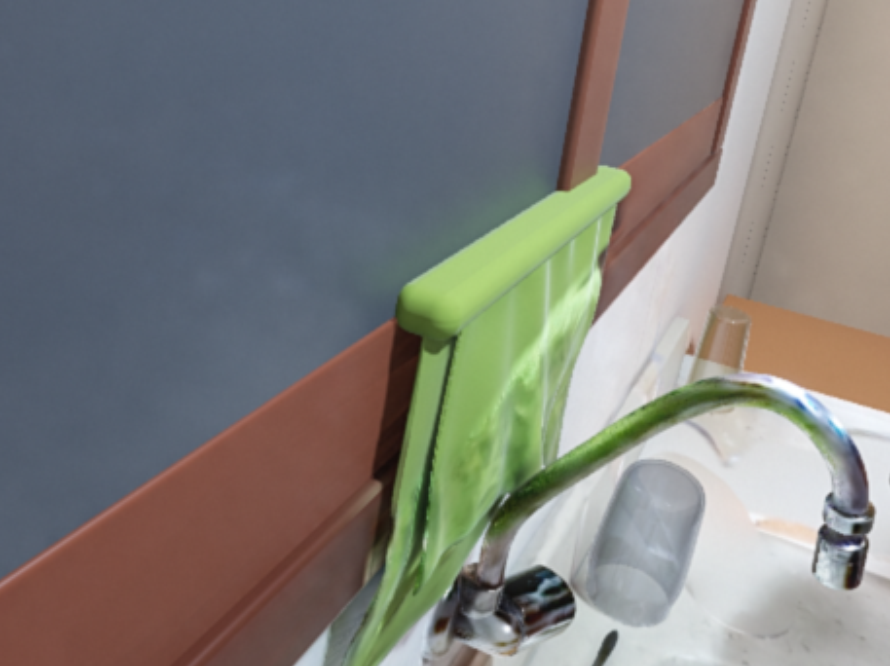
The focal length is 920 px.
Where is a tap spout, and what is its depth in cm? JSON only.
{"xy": [842, 559], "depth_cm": 41.6}
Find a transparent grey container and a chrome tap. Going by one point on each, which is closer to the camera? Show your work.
Transparent grey container: pixel (641, 534), depth ≈ 71.1 cm
Chrome tap: pixel (462, 608), depth ≈ 51.2 cm
Compare the depths: 51.2 < 71.1
Closer to the camera: chrome tap
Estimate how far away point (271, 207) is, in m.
0.247
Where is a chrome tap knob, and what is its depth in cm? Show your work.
Location: (526, 598)
Edge pixels: (510, 615), (572, 592)
Span in pixels = √((572 - 510)² + (615 - 592)²) = 66 px
Actual span ≈ 4.0 cm
Depth = focal length × actual span / span in pixels = 920 × 4.0 / 66 = 55.8 cm
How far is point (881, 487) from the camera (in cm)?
99.3
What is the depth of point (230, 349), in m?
0.246
